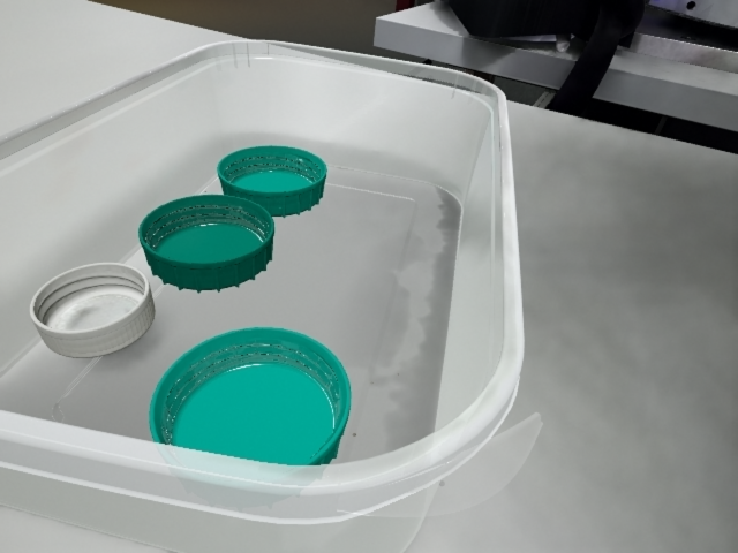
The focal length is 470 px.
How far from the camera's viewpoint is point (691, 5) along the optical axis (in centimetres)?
42.2

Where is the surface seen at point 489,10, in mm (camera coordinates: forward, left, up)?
(366, -93, 205)

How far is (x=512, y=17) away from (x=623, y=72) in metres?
0.093

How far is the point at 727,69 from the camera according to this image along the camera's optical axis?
38.8 centimetres

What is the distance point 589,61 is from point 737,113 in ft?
0.361

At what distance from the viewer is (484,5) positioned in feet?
1.211

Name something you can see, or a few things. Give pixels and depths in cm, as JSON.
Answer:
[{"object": "small white cap", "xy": [89, 298], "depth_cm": 13.4}, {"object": "green cap", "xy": [180, 242], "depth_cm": 16.0}]

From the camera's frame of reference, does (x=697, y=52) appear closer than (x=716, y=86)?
No

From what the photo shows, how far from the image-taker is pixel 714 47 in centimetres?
38.5

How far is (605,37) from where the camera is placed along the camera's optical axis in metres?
0.347

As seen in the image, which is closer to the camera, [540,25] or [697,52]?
[540,25]

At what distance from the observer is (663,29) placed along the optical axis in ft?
1.417

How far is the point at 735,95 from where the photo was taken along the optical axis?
1.099 feet

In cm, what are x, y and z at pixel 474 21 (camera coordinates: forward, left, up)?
(38.0, -8.5, 20.5)

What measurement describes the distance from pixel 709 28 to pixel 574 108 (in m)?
0.243

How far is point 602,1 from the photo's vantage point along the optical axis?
34.9 cm

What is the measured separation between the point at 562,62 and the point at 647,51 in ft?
0.314
